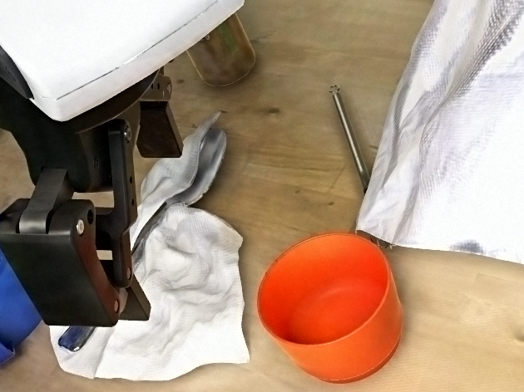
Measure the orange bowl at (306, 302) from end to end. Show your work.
Real size ≈ 8.3 cm
Endpoints: (290, 248), (384, 365)
Size in pixels = √((384 - 290)² + (365 - 248)²) = 150 px
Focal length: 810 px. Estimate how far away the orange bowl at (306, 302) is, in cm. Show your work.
Depth = focal length · real size / size in pixels = 810 · 8.3 / 150 = 44.8 cm
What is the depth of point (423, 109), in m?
0.457
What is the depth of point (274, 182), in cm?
56.4
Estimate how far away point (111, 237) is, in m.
0.322
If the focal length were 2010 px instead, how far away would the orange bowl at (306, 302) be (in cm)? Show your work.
Depth = focal length · real size / size in pixels = 2010 · 8.3 / 150 = 111.2 cm
